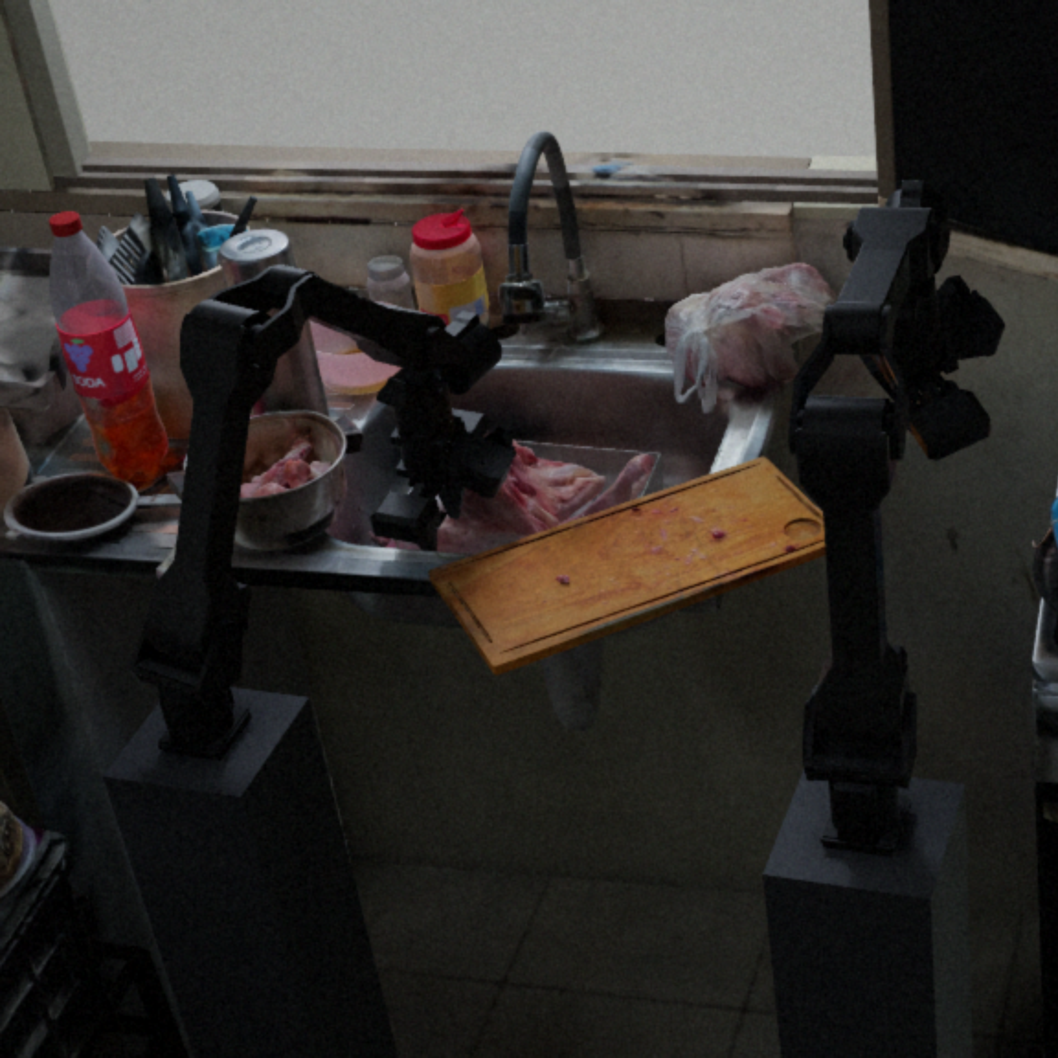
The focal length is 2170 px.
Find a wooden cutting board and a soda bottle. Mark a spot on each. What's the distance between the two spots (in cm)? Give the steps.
Wooden cutting board: at (616, 577), depth: about 211.1 cm
Soda bottle: at (118, 370), depth: about 227.7 cm
Gap in the image plane: about 57.1 cm
Depth gap = 227.7 - 211.1 = 16.6 cm
Straight-line distance = sqrt(gap in the image plane^2 + depth gap^2) = sqrt(57.1^2 + 16.6^2) = 59.5 cm
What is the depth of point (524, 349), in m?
2.512
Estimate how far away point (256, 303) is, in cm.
194.5
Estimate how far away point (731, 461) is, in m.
2.293
